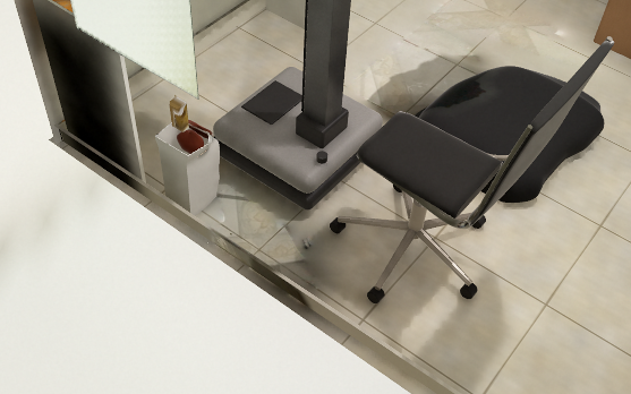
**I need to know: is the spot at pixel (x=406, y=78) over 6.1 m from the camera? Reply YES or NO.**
NO

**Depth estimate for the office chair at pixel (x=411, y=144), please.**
Around 2.49 m

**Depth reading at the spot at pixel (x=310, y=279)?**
Around 2.69 m

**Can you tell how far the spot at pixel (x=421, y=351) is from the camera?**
Around 2.52 m

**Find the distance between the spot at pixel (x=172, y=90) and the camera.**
Around 3.29 m

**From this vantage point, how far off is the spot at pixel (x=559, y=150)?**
Around 3.00 m

